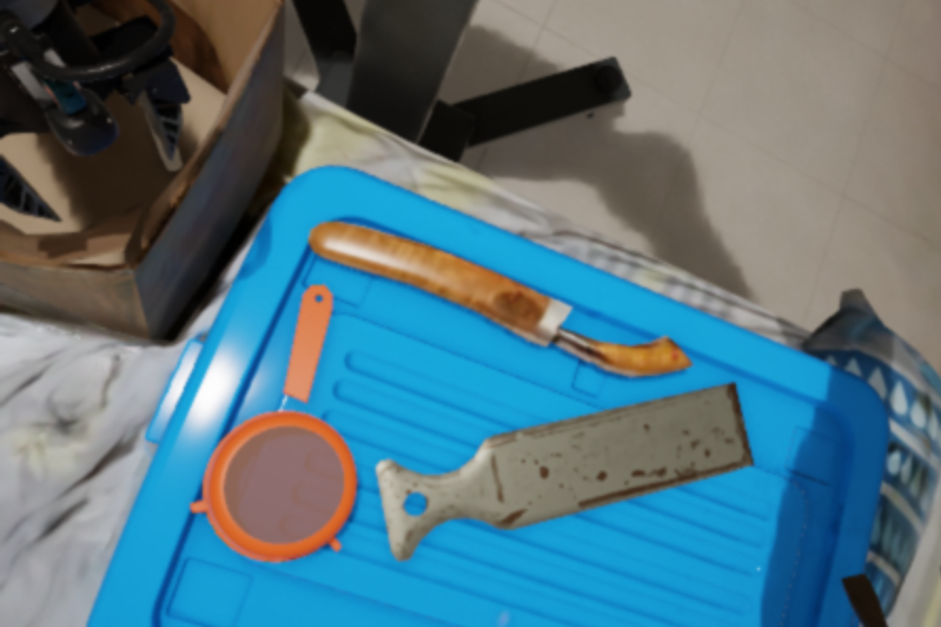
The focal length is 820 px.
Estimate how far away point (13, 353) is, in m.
0.777
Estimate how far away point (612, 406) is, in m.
0.844
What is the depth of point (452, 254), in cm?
81.2
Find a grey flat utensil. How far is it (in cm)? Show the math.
Pixel: (674, 442)
Edges: (384, 512), (746, 429)
Span in pixels = sqrt((746 - 384)**2 + (512 - 429)**2) = 371 px
True span ~ 38.3 cm
Distance = focal length * true span / span in pixels = 820 * 38.3 / 371 = 84.7 cm
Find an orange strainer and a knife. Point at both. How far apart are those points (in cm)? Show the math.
Orange strainer: at (294, 478), depth ~ 68.7 cm
Knife: at (370, 248), depth ~ 77.8 cm
Difference in the image plane ~ 20.3 cm
Depth difference = 77.8 - 68.7 = 9.1 cm
Total distance = sqrt(difference in the image plane**2 + depth difference**2) = sqrt(20.3**2 + 9.1**2) = 22.2 cm
